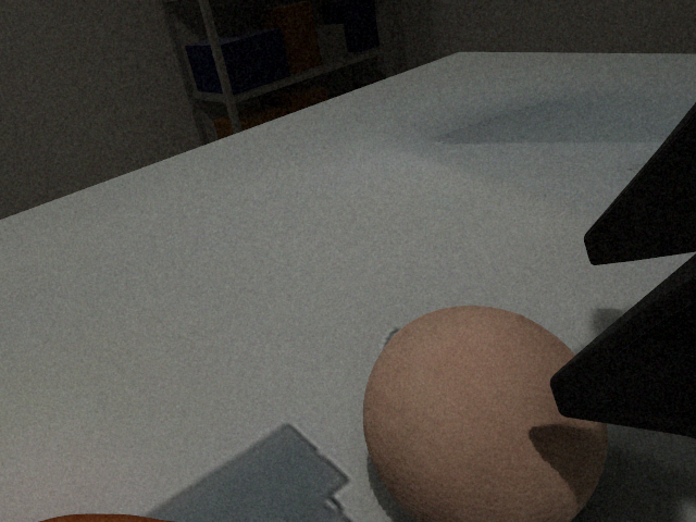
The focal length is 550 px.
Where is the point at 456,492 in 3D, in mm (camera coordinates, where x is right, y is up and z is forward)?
(34, -72, 173)

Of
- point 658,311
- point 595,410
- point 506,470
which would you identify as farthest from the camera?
point 506,470

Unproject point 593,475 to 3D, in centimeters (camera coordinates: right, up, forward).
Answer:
(8.0, -7.0, 18.1)

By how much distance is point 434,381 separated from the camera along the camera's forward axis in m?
0.179

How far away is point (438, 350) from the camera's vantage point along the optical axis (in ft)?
0.610

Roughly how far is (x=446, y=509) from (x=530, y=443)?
35 millimetres

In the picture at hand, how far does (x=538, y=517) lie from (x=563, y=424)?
3.0 cm

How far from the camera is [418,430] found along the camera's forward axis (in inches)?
7.00

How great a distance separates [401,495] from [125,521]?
0.090 metres

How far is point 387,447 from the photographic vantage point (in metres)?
0.188

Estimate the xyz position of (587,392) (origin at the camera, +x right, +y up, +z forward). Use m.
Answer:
(0.059, -0.032, 0.136)

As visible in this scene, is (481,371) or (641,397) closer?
(641,397)

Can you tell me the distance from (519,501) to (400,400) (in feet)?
0.151

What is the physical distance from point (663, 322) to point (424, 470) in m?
0.090

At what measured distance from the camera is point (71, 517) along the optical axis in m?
0.169

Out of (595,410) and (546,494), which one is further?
(546,494)

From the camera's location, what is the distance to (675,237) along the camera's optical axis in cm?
18.7

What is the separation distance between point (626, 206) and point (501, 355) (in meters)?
0.066

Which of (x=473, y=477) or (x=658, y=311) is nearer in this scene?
(x=658, y=311)

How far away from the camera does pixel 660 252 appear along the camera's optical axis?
19.1cm

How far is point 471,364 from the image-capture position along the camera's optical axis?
0.584 ft

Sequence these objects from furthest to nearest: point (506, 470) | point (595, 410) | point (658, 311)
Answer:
point (506, 470), point (595, 410), point (658, 311)

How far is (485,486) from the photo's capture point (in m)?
0.169
